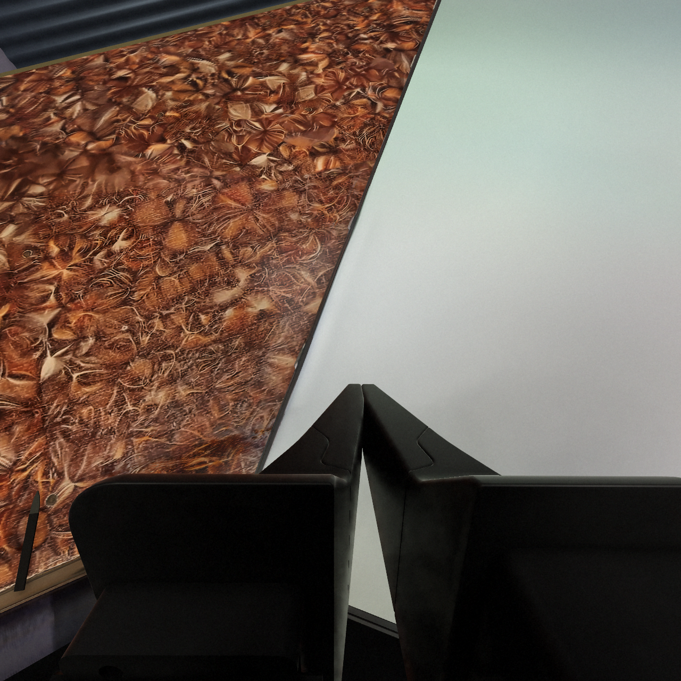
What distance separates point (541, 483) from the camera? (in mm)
Depth: 35 millimeters.

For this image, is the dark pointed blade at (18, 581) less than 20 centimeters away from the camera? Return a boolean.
false

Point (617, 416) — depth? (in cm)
Maybe 28.4 centimeters.

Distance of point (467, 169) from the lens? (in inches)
Depth: 15.8 inches.

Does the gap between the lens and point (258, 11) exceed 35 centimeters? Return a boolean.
true

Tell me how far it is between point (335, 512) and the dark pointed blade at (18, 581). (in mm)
Roughly 421 millimeters.

